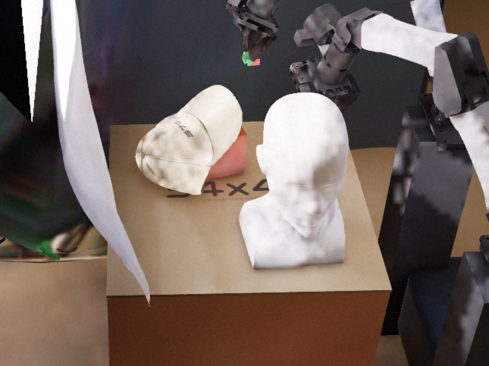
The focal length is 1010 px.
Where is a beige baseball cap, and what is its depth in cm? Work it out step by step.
Location: (217, 111)
Edge pixels: (159, 185), (222, 85)
Size in the image = √((222 − 159)² + (185 − 85)²) = 118 px
Real size ≈ 24.4 cm
Depth = focal length × real size ÷ size in the image = 1010 × 24.4 ÷ 118 = 208.8 cm
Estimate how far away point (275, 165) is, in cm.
177.1
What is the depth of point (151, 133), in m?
2.037
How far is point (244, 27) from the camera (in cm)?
209.4
